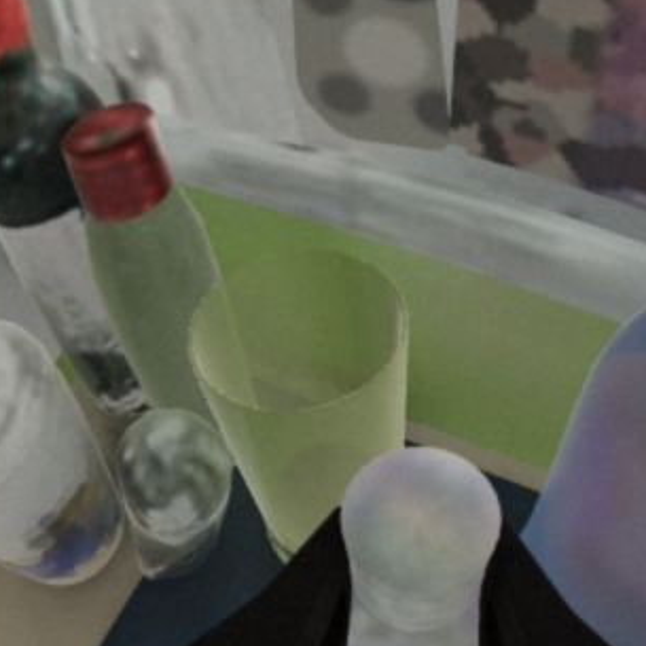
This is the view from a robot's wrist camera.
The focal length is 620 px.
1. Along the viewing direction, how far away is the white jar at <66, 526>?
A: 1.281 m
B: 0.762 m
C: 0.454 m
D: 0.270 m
D
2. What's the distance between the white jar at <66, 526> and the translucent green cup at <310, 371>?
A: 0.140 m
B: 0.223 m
A
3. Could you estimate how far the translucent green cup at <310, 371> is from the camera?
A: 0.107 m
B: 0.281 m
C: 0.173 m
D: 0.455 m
B
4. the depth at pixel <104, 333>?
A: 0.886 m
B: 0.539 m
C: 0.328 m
C
